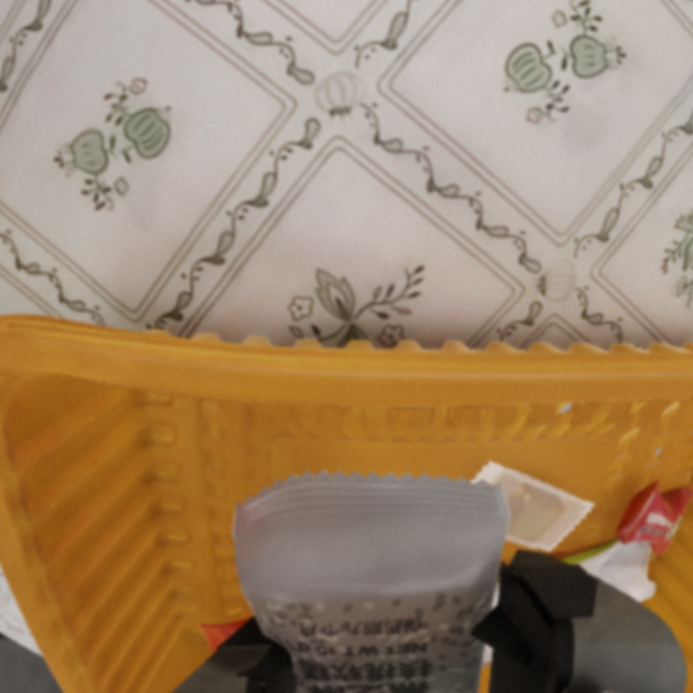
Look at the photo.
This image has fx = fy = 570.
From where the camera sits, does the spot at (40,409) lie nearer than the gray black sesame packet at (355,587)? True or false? False.
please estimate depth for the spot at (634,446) The camera is 0.199 meters from the spot at (634,446).
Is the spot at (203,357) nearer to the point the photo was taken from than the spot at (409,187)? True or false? True.
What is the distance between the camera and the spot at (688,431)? It's 0.197 meters away.
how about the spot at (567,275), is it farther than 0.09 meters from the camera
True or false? True.
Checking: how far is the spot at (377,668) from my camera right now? Close to 0.095 meters.
